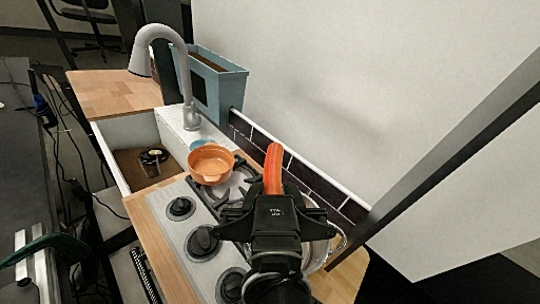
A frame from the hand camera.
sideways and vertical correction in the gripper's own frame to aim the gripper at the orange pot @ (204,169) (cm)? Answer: left by 14.4 cm, down by 3.9 cm
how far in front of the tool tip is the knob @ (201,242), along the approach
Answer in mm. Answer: 21 mm
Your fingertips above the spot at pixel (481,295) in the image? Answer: yep
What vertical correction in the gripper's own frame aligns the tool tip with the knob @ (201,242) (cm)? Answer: down by 9.8 cm
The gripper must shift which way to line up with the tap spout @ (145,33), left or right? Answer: left
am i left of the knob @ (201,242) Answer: nope
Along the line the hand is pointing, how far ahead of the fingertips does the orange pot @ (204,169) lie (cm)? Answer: 15.2 cm
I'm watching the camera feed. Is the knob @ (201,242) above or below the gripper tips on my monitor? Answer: below
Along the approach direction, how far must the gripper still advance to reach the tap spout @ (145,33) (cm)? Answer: 20.0 cm
